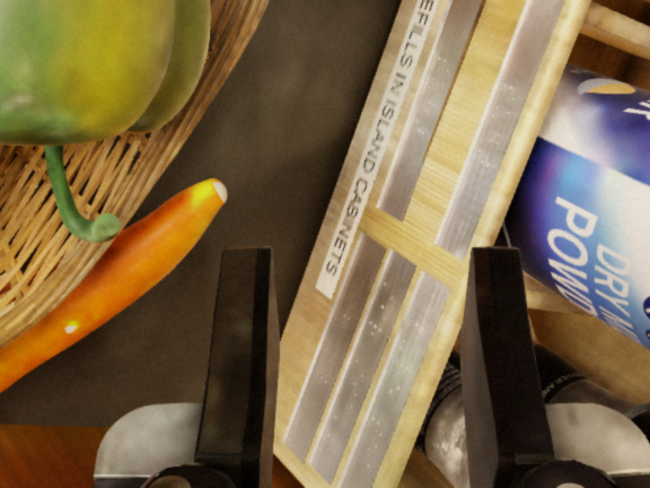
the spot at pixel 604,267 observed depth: 31.5 centimetres
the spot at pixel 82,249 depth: 30.1 centimetres
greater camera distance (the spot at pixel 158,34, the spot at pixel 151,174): The spot at pixel 151,174
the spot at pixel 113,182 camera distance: 30.6 centimetres
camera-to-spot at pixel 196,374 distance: 41.1 centimetres
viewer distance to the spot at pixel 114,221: 27.7 centimetres
